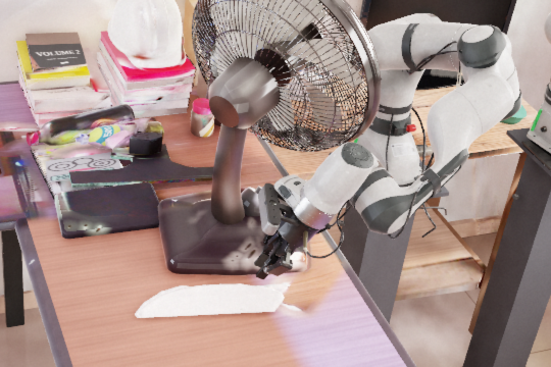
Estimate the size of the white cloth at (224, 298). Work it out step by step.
Physical span ≈ 30.9 cm
Opposite edges: (144, 302), (283, 296)
Span in pixels = √((283 - 144)² + (302 - 296)²) = 139 px
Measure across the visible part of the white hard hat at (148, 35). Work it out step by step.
Physical span ≈ 21.2 cm
Opposite edges: (108, 35), (183, 35)
Span in pixels = 183 - 108 = 75 px
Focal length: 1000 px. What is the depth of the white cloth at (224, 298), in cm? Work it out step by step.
Distance = focal length · physical span / span in pixels = 1000 · 30.9 / 139 = 222.3 cm
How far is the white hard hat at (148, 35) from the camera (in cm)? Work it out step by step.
Distance = focal length · physical span / span in pixels = 1000 · 21.2 / 75 = 282.7 cm
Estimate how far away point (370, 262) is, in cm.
268.5
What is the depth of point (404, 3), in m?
3.12
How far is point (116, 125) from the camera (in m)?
2.64
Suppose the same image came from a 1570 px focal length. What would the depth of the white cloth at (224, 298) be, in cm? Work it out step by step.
Distance = focal length · physical span / span in pixels = 1570 · 30.9 / 139 = 349.0 cm
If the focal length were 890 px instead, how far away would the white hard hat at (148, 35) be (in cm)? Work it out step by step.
Distance = focal length · physical span / span in pixels = 890 · 21.2 / 75 = 251.6 cm
